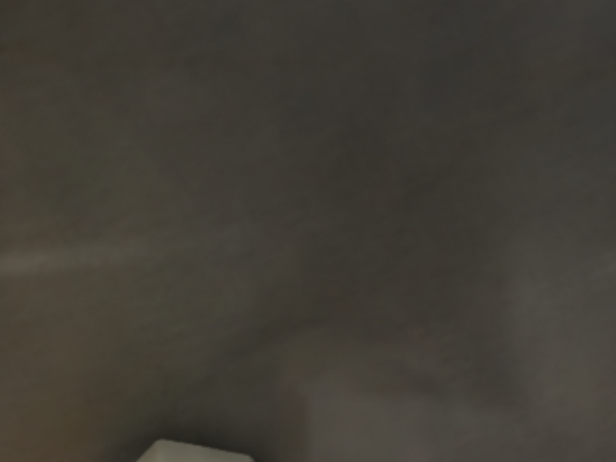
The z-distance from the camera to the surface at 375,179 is 10.1 centimeters.
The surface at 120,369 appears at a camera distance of 10.4 centimeters.
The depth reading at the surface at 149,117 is 9.8 centimeters.
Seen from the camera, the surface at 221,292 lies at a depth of 10.3 centimeters.
